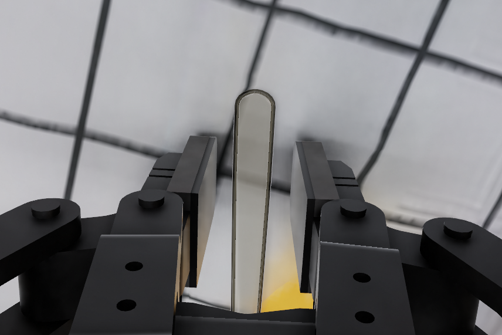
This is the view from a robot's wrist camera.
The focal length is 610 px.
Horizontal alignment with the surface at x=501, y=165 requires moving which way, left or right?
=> right
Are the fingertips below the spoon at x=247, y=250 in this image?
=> no
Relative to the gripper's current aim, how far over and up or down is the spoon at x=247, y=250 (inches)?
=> 0.1 in to the left, 1.0 in down
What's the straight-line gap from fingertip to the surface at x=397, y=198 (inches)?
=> ~1.7 in
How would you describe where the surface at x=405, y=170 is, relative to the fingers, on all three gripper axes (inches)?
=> 1.6 in to the right, 0.0 in up, 0.4 in forward
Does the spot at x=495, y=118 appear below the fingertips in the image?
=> no
